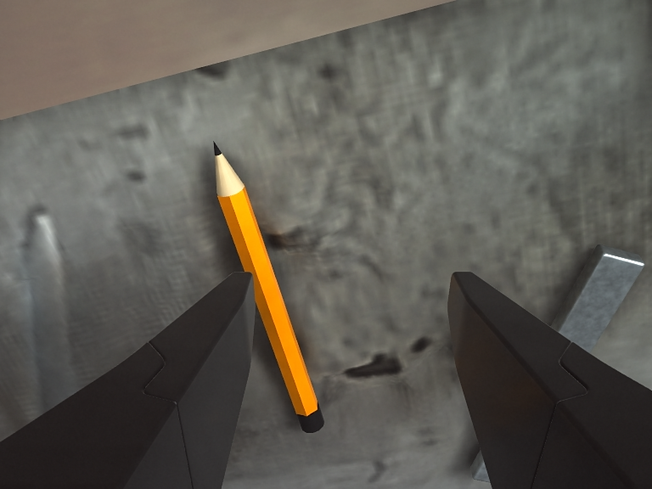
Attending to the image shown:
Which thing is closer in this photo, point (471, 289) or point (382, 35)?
point (471, 289)

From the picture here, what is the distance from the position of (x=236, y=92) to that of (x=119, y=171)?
41 mm

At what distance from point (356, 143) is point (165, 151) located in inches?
2.05

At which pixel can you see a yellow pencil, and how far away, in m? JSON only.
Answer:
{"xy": [272, 316], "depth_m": 0.215}

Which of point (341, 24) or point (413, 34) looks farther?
point (413, 34)

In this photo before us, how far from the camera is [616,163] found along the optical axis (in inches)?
7.77

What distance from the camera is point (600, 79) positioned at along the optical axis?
18.5 centimetres

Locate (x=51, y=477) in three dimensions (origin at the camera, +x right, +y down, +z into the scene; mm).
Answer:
(-30, 26, 78)

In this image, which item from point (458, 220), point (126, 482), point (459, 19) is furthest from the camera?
point (458, 220)

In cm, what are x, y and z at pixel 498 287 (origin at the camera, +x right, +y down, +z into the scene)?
(5.3, 1.3, 21.9)

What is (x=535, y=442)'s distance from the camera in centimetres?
10.3

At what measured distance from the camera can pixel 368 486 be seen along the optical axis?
26.5 cm

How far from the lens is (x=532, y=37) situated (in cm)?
17.9

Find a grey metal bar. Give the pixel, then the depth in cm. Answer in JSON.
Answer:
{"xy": [581, 310], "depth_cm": 21.7}

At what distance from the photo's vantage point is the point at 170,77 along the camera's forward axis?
0.613 feet

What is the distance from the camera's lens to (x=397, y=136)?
0.193 metres

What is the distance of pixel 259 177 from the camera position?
20.0 cm

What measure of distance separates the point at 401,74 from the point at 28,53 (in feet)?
0.291

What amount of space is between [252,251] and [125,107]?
52 millimetres
